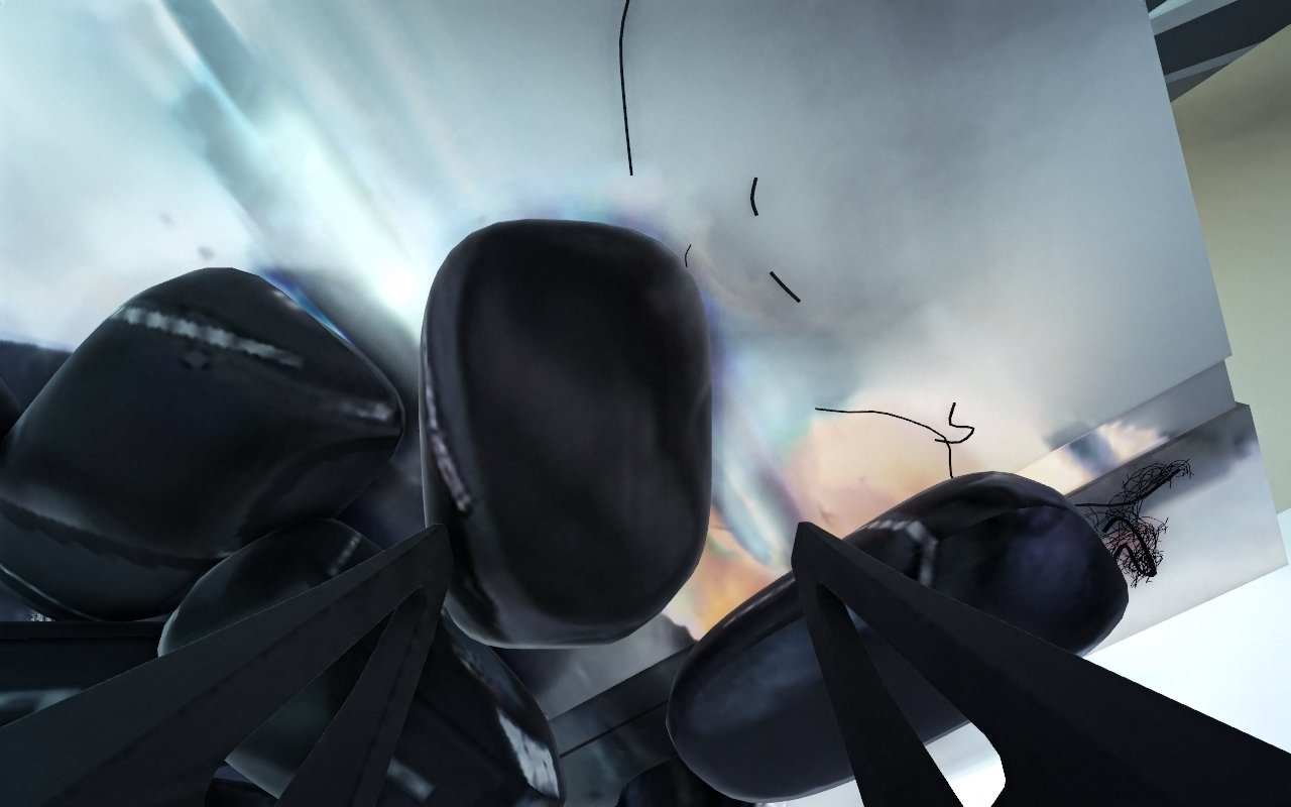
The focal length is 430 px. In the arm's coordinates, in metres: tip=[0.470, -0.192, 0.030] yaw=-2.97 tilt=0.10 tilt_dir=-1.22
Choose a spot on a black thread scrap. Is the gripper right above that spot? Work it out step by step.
Black thread scrap: pixel (1112, 522)
Where the gripper would land: (625, 533)
Gap right in the picture: about 0.179 m
Gap up in the picture: about -0.021 m, after correcting for the viewing angle (in raw pixels, the point is above the landing spot)
Picture right, in the arm's axes = (cos(yaw), sin(yaw)) = (cos(-2.97), sin(-2.97)) = (-0.985, -0.171)
Picture up, in the arm's axes = (-sin(yaw), cos(yaw)) = (0.171, -0.985)
Move = gap right * picture right + gap up * picture up = 0.179 * (-0.985, -0.171) + (-0.021) * (0.171, -0.985) = (-0.180, -0.010) m
Goal = tip + move = (0.470, -0.192) + (-0.180, -0.010) = (0.290, -0.202) m
Length of the move = sqrt((-0.180)^2 + (-0.010)^2) = 0.180 m
Lined up (within 0.02 m)? 0.180 >= 0.02, so no
